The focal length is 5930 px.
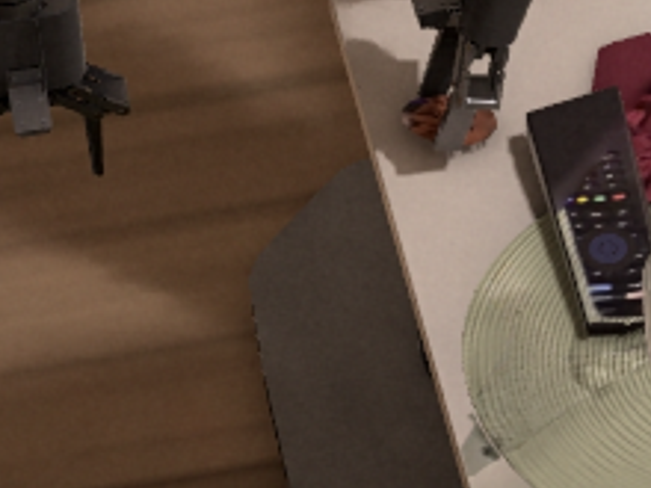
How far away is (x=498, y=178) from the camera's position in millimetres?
4470

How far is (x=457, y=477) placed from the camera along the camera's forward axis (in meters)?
5.184

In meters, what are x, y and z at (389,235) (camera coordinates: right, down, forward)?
(0.058, -0.008, 5.379)

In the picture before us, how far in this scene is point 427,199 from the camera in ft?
14.636

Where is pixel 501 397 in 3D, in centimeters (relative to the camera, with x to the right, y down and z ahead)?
(12.8, 11.2, 432.4)

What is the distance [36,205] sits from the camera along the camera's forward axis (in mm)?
5489

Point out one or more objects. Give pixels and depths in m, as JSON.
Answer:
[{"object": "green round placemat", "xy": [525, 320], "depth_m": 4.372}, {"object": "black remote control", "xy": [590, 146], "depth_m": 4.444}]

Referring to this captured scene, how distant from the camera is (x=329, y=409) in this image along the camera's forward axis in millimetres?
5245

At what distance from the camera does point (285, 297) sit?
5.337 metres

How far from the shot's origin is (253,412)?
208.83 inches

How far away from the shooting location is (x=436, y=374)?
4.348 meters
